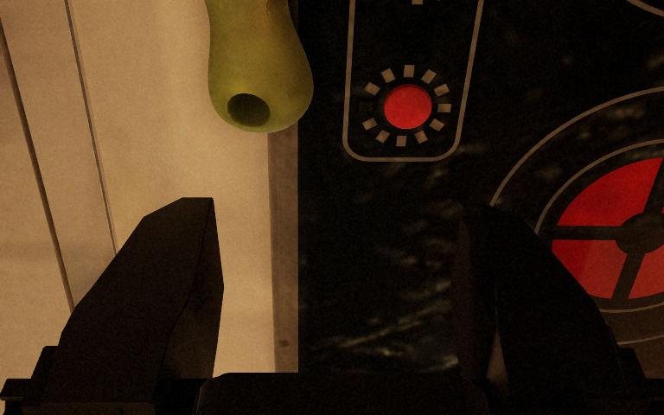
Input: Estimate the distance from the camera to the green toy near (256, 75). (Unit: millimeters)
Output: 145 millimeters.
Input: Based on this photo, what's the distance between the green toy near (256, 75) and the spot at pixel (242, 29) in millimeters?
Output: 9 millimeters.
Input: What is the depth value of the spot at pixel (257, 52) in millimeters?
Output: 143 millimeters.
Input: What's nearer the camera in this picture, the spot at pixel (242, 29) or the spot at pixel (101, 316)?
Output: The spot at pixel (101, 316).
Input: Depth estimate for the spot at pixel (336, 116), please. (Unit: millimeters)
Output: 174 millimeters.
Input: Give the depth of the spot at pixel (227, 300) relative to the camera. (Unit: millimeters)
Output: 216 millimeters.
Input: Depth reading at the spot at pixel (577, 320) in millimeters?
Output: 103 millimeters.
